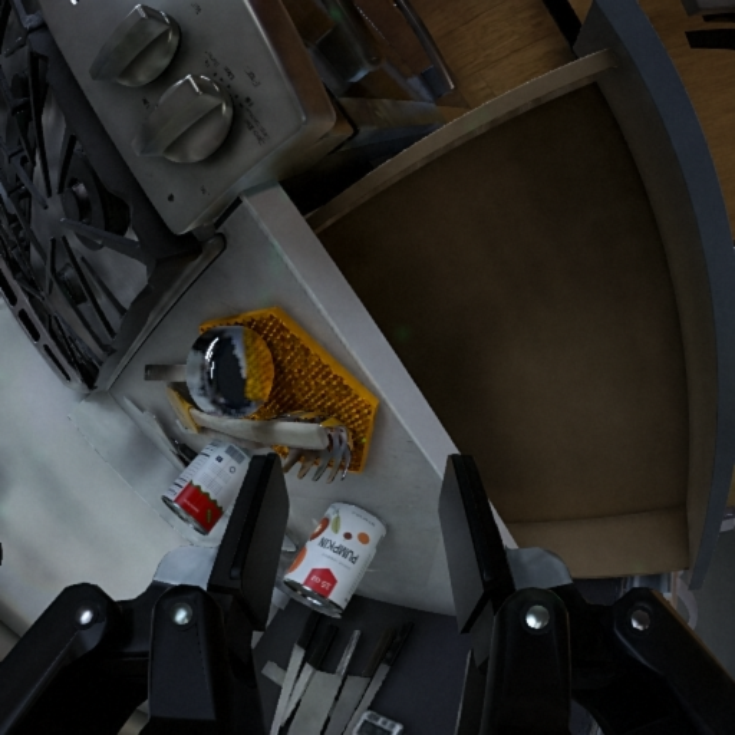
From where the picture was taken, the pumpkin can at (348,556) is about 34 centimeters away.
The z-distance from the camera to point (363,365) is 25 centimeters.
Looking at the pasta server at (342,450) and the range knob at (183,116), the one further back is the pasta server.
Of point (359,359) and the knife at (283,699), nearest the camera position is point (359,359).
